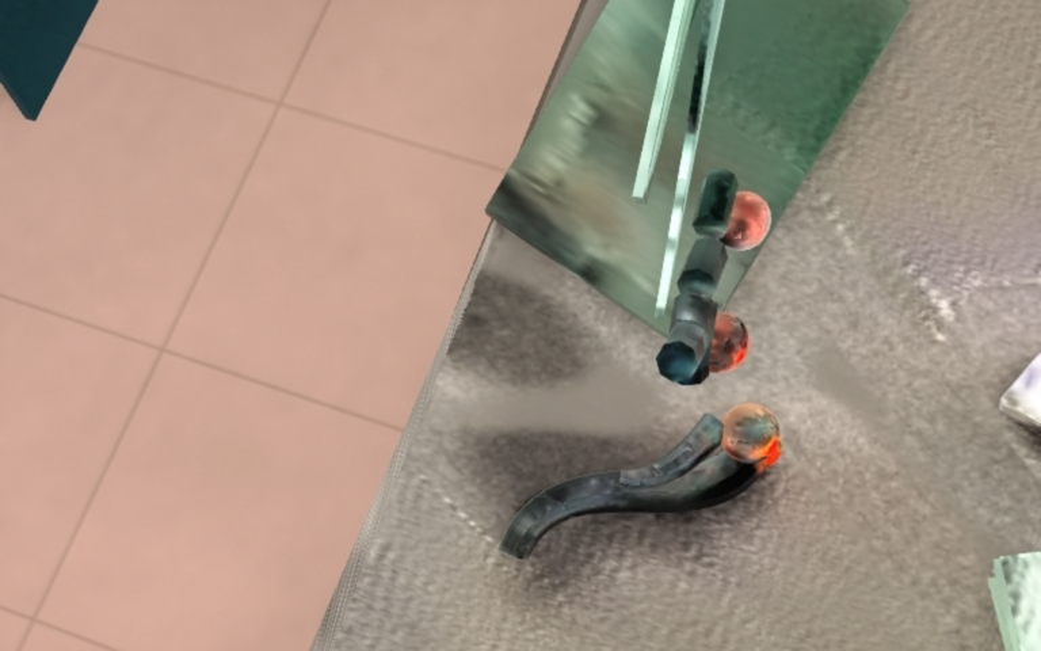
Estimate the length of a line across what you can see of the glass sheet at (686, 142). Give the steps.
True span ≈ 15.9 cm
Edges: (560, 82), (795, 194)
Span in pixels = √((795 - 560)² + (194 - 82)²) = 260 px
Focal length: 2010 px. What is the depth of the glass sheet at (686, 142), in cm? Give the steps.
Depth = focal length × true span / span in pixels = 2010 × 15.9 / 260 = 122.9 cm
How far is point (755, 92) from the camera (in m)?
1.20
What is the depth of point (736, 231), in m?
1.11
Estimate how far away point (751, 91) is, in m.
1.20
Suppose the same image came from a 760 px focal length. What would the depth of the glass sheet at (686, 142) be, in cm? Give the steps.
Depth = focal length × true span / span in pixels = 760 × 15.9 / 260 = 46.5 cm
